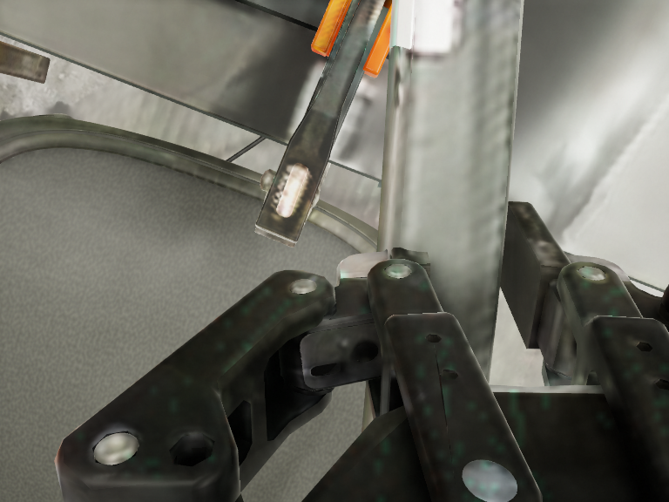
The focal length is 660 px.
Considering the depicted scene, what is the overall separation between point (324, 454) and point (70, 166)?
13.56 inches

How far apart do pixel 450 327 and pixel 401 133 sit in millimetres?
54

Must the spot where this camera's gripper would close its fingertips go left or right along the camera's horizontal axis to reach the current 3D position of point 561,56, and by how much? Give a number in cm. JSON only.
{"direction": "right", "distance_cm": 6.3}

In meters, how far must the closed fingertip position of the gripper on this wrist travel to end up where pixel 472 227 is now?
0.03

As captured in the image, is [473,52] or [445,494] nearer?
[445,494]

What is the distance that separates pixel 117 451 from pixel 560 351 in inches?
3.43

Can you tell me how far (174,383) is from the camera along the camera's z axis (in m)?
0.10

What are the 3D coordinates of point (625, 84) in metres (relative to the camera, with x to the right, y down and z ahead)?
(0.121, -0.069, 0.274)

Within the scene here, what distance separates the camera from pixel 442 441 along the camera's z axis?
0.264ft

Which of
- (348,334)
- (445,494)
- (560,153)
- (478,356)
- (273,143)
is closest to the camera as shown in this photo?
(445,494)

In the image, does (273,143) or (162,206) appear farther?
(273,143)

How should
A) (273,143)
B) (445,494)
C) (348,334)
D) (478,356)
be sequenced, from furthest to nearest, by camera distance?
1. (273,143)
2. (478,356)
3. (348,334)
4. (445,494)

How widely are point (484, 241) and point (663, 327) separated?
4.4 centimetres

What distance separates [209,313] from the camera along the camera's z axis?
1.928 ft

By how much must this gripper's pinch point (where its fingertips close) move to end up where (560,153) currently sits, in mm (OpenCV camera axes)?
(64, -36, 106)

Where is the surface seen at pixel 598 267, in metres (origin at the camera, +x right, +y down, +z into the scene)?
(0.052, 0.003, 0.129)

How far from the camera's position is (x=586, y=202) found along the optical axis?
282 millimetres

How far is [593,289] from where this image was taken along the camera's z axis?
0.12 meters

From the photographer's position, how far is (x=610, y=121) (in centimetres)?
27.7

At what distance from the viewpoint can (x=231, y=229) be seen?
0.60m

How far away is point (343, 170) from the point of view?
1.02m

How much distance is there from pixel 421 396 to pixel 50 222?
21.96 inches

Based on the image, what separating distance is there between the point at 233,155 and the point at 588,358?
94.3 centimetres

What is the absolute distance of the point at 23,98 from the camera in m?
1.01

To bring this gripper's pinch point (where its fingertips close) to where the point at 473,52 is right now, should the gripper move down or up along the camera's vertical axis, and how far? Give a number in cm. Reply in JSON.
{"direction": "up", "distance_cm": 3.6}

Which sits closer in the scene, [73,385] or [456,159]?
[456,159]

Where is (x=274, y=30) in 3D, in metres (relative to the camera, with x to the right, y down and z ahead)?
(-0.024, -0.090, 0.270)
